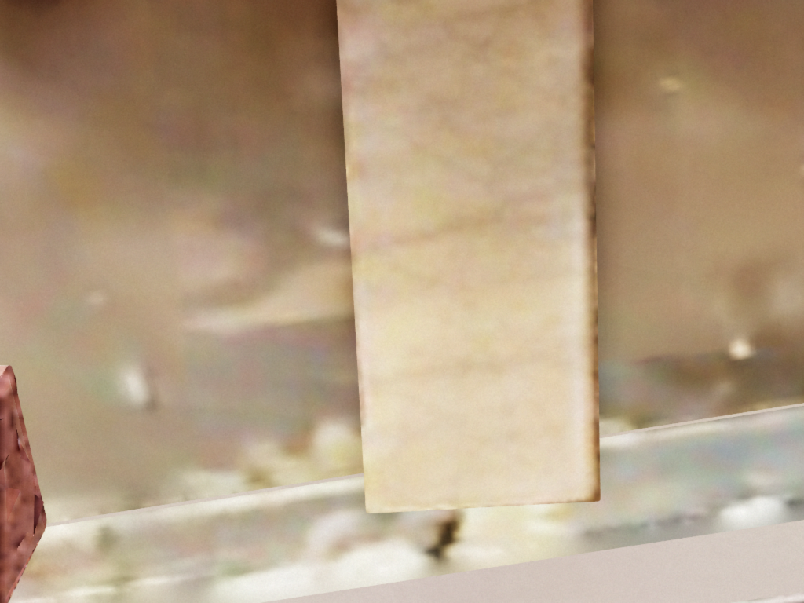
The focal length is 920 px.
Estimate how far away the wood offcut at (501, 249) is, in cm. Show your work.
Physical size ≈ 5.3 cm
Edge pixels: (351, 257), (596, 244)
Apparent size = √((596 - 351)² + (257 - 244)²) = 245 px
Depth = focal length × physical size / apparent size = 920 × 5.3 / 245 = 19.9 cm
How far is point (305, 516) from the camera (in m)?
0.24
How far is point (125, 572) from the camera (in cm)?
24.7
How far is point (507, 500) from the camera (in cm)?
21.3
